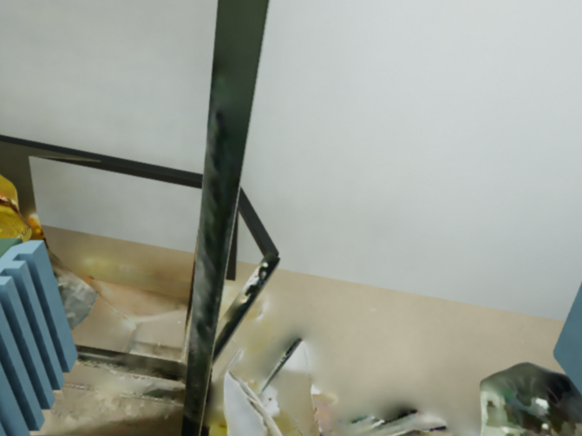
point (358, 327) depth from viewpoint = 110.6cm.
d(point (232, 125), point (358, 327)) = 89.6cm.
lens-to-point (232, 125) distance = 29.5cm.
sensor-to-point (238, 16) distance = 25.2cm.
point (535, 341) depth value = 117.9cm.
lens-to-point (81, 330) distance = 96.7cm.
sensor-to-point (236, 36) distance = 25.8cm.
range to point (396, 370) = 104.9cm.
